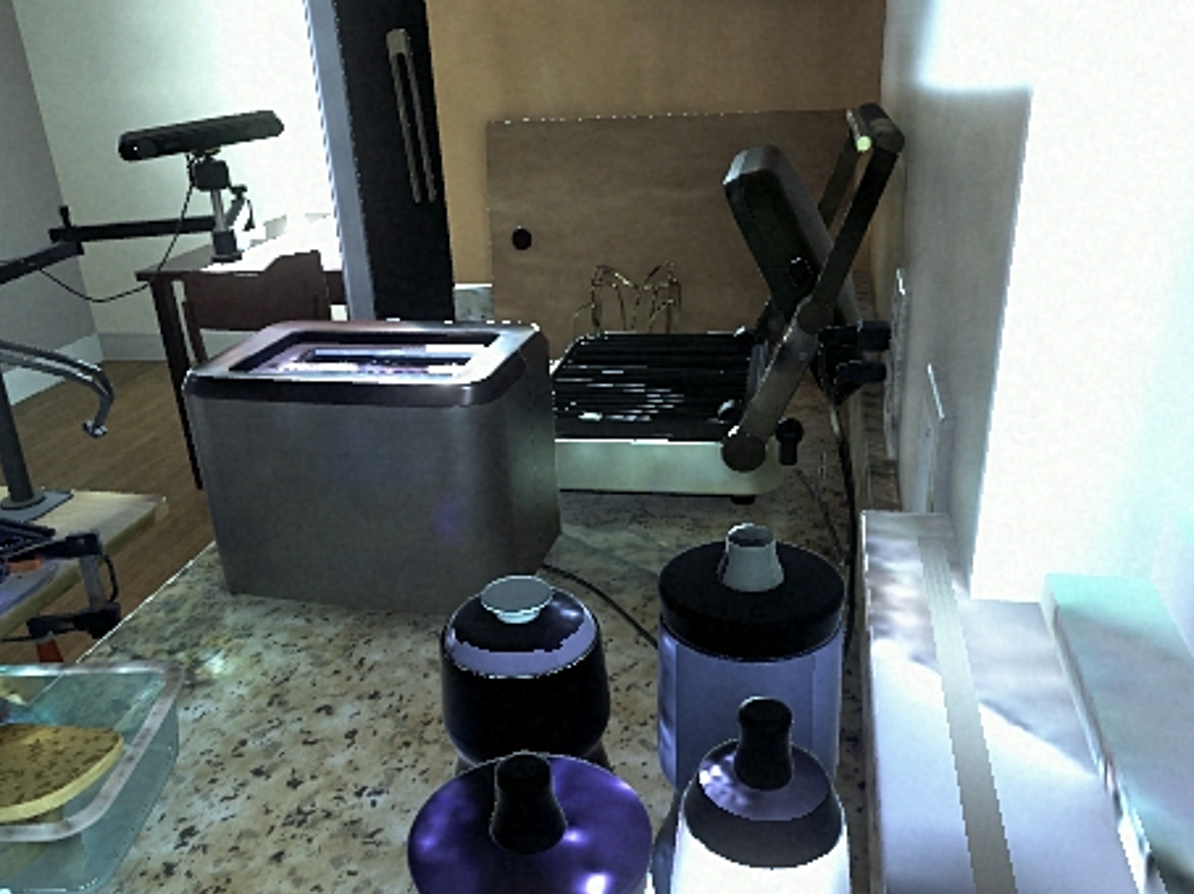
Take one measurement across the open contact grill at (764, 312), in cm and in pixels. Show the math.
Actual span ≈ 37.1 cm
Edges: (600, 494), (891, 174)
Span in the image = √((891 − 600)² + (494 − 174)²) = 433 px
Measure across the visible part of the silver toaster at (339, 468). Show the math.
Actual span ≈ 29.0 cm
Edges: (199, 468), (556, 468)
Span in the image = 556 − 199 = 357 px
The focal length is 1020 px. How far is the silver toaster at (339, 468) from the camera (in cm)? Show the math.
Depth = focal length × actual span ÷ span in the image = 1020 × 29.0 ÷ 357 = 82.9 cm
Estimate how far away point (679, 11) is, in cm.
125.5
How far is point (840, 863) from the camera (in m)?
0.311
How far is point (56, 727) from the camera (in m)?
0.679
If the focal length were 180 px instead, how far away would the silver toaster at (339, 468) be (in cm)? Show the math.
Depth = focal length × actual span ÷ span in the image = 180 × 29.0 ÷ 357 = 14.6 cm
